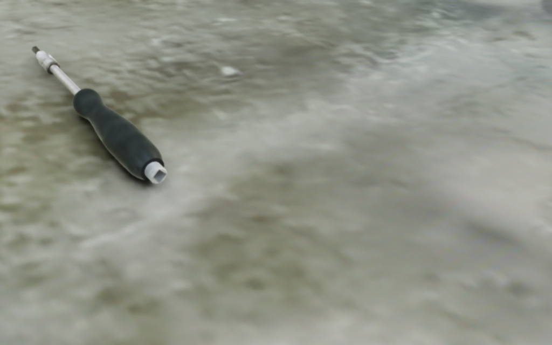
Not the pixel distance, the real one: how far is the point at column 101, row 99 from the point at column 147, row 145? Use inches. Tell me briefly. About 2.6 in apart.
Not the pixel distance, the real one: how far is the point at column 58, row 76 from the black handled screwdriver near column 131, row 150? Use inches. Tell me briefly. About 4.4 in apart.
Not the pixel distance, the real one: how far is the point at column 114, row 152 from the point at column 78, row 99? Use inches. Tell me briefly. About 2.2 in apart.
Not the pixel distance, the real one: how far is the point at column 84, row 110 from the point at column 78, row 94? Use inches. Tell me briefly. About 0.5 in apart.
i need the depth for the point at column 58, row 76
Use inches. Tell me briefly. About 19.6 in from the camera.
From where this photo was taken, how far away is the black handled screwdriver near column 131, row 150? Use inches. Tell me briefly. Depth: 16.6 in.
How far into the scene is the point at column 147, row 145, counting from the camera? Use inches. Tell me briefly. It's 16.7 in away.
